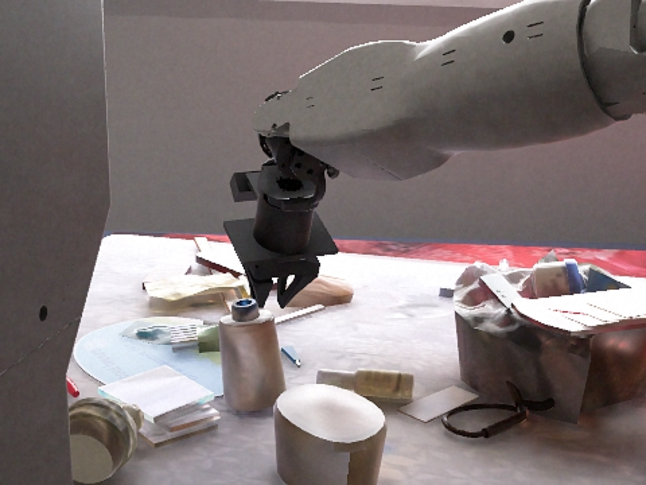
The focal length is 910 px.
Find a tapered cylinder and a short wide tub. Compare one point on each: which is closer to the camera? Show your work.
Tapered cylinder: pixel (256, 341), depth ≈ 85.1 cm
Short wide tub: pixel (346, 422), depth ≈ 72.9 cm
Depths: 72.9 < 85.1
Closer to the camera: short wide tub
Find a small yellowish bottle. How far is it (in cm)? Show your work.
Pixel: (388, 384)
Opposite edges: (316, 377), (414, 386)
Size in pixels = sqrt((414 - 316)^2 + (386 - 377)^2) = 98 px
True size ≈ 9.9 cm
Distance from the camera = focal length * true size / size in pixels = 910 * 9.9 / 98 = 91.9 cm
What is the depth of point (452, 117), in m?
0.680
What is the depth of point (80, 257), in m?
0.479
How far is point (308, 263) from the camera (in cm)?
92.8
